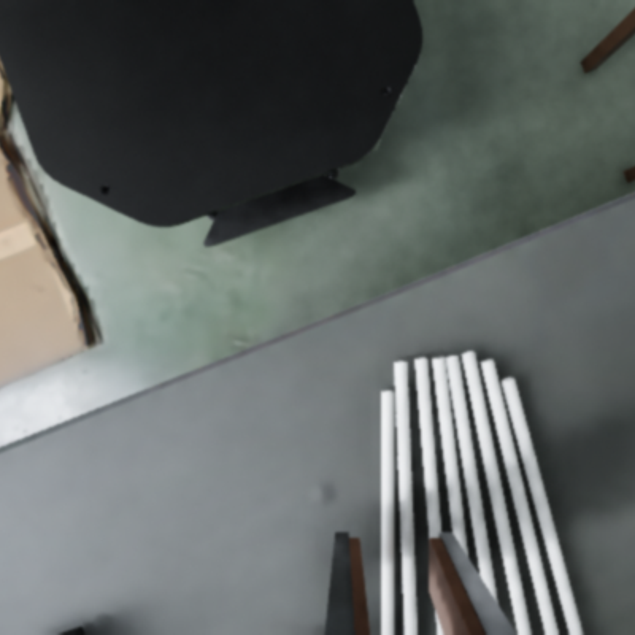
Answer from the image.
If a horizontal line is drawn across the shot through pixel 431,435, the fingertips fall below it.
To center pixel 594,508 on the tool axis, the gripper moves 6 cm right and 1 cm up.
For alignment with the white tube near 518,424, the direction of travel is right.
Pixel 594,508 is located 6 cm from the end effector's fingertips.
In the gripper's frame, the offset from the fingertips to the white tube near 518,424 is 4 cm right, 4 cm up and 1 cm forward.
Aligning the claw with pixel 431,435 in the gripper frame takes 1 cm right and 3 cm up.
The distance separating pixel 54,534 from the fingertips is 10 cm.
